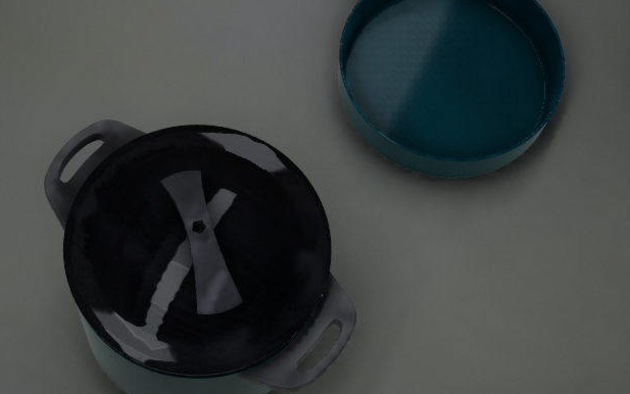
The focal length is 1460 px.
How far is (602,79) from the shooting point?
2.505 feet

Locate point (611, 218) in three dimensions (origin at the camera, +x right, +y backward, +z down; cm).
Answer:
(14.9, -73.3, 1.1)

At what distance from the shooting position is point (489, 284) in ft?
2.35

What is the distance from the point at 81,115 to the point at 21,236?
7.0cm

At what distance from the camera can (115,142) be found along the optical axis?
64.1cm

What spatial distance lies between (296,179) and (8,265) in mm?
160

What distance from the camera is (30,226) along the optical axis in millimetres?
708

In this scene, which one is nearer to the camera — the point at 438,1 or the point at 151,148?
the point at 151,148

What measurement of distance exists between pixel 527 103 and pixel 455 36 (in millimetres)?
52

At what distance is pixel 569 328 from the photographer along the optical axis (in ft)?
2.33

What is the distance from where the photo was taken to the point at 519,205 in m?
0.73

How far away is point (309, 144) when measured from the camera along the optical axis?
0.74 m

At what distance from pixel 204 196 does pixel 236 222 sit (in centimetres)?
1.8

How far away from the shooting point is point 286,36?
75.9 cm

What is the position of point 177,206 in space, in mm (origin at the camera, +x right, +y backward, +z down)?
(-57, -608, 4)

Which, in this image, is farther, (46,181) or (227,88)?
(227,88)

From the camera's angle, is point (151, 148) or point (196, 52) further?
point (196, 52)
